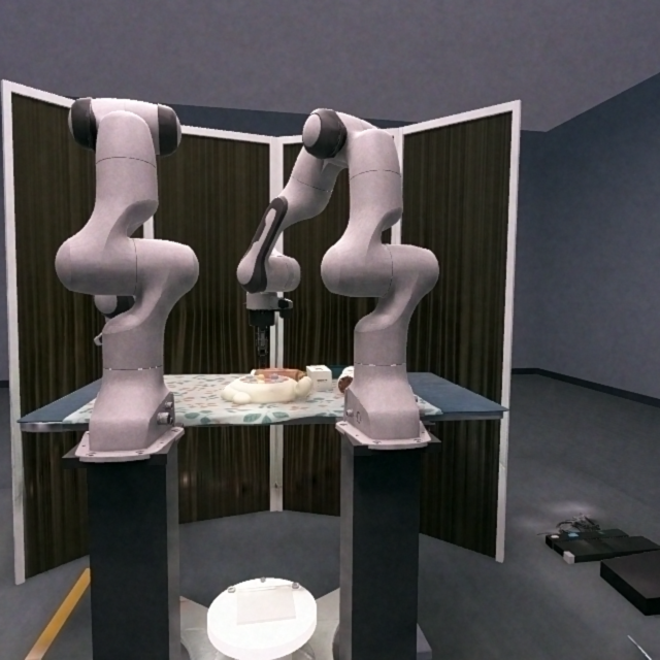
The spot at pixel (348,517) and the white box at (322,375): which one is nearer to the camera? spot at pixel (348,517)
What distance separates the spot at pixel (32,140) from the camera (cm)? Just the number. 166
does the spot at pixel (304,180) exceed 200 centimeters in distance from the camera no
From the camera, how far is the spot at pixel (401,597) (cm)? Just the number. 101
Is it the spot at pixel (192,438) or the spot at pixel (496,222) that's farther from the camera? spot at pixel (192,438)
